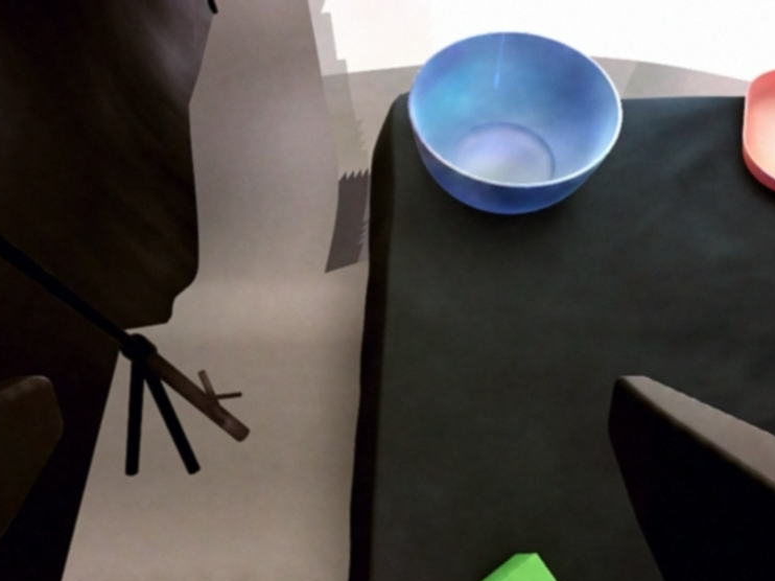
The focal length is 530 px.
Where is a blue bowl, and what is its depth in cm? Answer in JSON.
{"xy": [513, 126], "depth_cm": 44.5}
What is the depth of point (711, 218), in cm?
41.3
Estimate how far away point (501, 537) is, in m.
0.32
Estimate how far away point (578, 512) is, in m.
0.32
